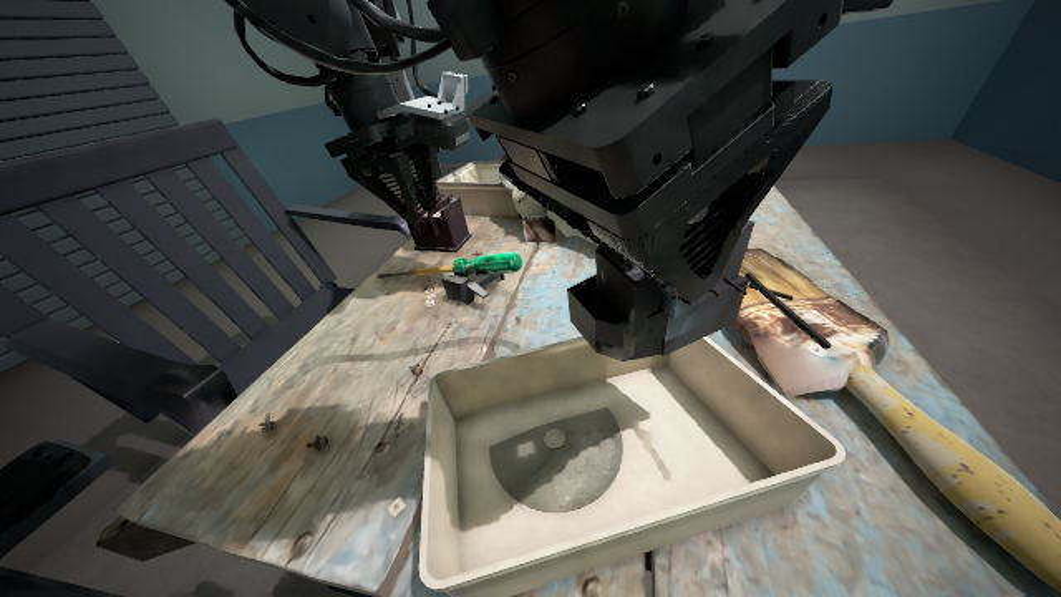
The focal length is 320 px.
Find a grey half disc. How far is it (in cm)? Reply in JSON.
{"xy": [582, 466], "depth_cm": 22.3}
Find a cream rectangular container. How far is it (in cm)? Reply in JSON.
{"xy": [682, 461], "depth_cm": 21.9}
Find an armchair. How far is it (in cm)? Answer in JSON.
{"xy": [153, 388], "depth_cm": 42.1}
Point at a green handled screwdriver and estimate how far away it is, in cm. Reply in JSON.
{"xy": [498, 264], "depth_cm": 37.1}
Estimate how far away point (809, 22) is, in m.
0.066
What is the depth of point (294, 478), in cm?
24.9
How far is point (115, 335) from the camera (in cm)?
62.3
